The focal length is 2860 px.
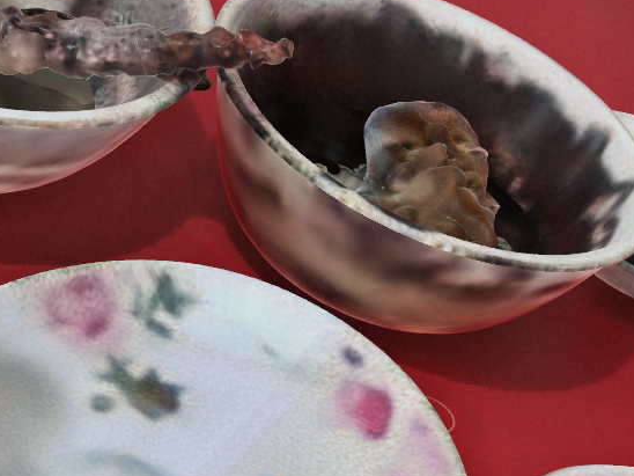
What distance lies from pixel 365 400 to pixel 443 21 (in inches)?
5.56

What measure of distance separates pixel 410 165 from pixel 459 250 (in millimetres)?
65

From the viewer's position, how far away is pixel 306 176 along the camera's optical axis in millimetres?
700

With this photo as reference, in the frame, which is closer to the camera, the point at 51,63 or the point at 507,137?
the point at 51,63

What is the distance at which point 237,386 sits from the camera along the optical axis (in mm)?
696

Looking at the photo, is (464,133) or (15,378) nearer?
(15,378)

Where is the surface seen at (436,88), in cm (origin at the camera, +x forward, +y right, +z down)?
(80.4, 3.4, -4.2)

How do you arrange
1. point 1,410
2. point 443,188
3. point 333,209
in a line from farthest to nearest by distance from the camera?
1. point 443,188
2. point 333,209
3. point 1,410

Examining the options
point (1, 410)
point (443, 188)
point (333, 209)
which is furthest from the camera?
point (443, 188)

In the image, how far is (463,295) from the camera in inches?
28.19

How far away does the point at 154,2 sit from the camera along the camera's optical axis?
2.490 ft

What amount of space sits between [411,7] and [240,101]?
0.335ft

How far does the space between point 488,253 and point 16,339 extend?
0.386 feet

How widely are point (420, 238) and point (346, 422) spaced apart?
4.8 cm

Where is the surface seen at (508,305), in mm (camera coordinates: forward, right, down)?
(726, 49, 17)

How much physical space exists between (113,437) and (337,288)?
0.086 metres

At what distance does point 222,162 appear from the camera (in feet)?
2.426

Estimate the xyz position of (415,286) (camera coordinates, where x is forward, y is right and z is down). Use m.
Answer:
(0.713, 0.025, 0.012)

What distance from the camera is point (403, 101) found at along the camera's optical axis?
80.3cm

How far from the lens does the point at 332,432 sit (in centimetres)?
69.5

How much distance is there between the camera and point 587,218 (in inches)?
30.45

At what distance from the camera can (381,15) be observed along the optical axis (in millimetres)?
798

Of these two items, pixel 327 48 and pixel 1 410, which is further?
pixel 327 48
